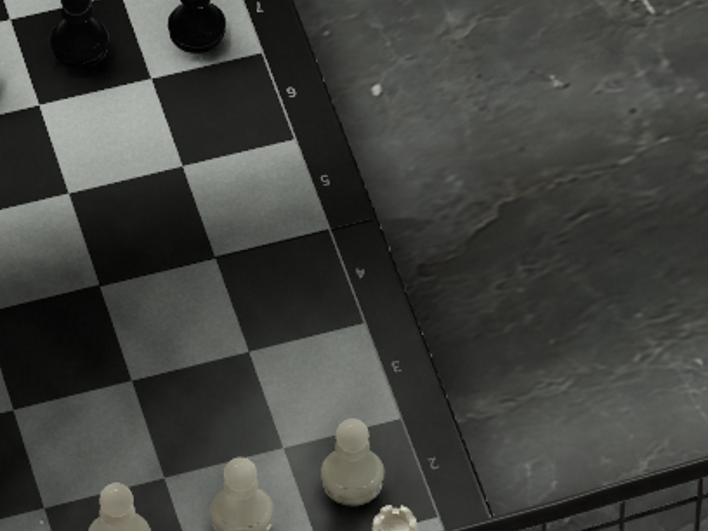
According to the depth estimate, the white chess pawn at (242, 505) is 110.6 centimeters from the camera.
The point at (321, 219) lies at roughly 117.6 centimeters from the camera.
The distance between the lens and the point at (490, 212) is 119.9 centimeters.
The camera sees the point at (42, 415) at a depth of 113.7 centimeters.
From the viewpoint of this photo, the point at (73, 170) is 118.6 centimeters away.
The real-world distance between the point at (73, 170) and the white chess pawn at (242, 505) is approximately 12.6 centimeters.
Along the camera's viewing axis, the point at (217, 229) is 117.4 centimeters out.
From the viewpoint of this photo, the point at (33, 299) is 116.0 centimeters away.
